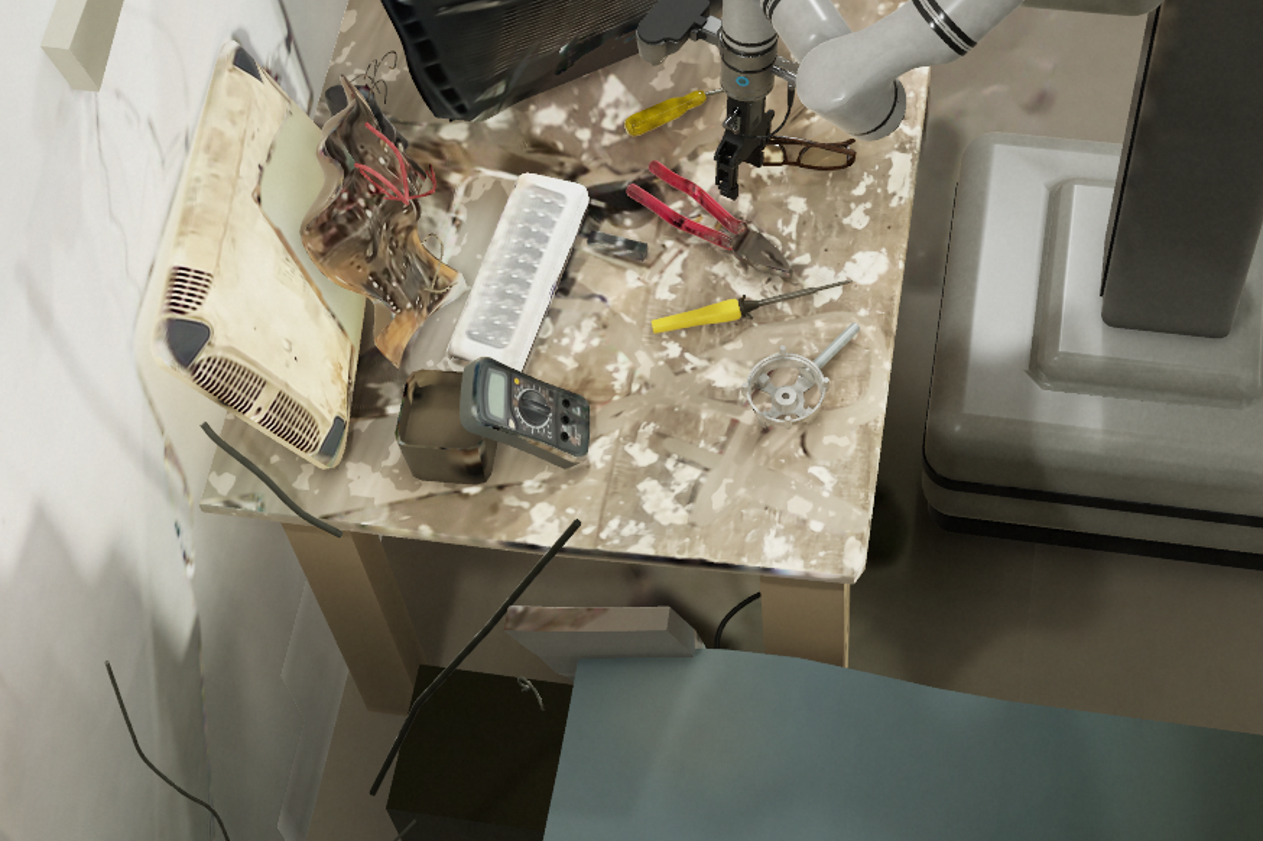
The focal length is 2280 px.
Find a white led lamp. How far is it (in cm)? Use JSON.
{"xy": [483, 322], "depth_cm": 242.3}
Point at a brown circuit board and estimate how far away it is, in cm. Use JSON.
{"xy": [406, 283], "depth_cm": 242.7}
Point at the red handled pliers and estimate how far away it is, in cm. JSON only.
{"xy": [742, 247], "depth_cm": 247.0}
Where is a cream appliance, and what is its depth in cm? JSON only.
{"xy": [226, 268], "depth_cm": 223.6}
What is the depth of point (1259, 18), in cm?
230.5
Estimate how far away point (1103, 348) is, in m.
2.837
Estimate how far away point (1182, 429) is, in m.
2.817
